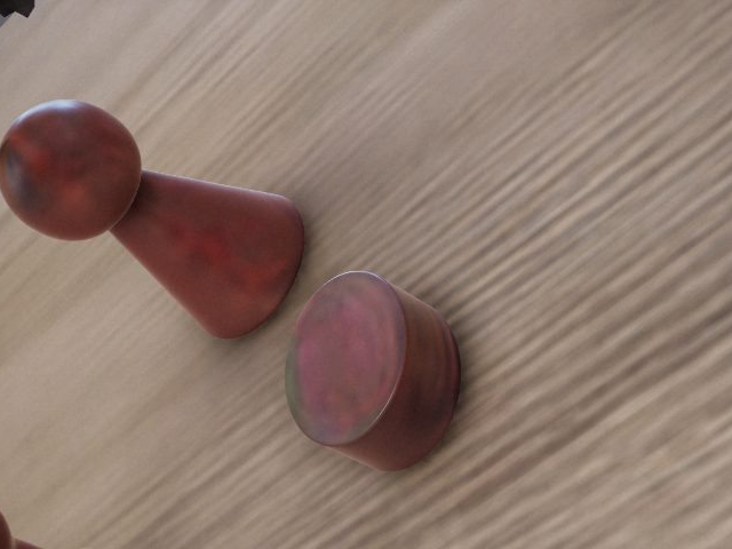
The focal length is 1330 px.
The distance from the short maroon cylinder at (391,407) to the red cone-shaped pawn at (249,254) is 7.3 cm.
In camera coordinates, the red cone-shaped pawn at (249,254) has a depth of 31.6 cm.
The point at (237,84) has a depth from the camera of 37.6 cm.
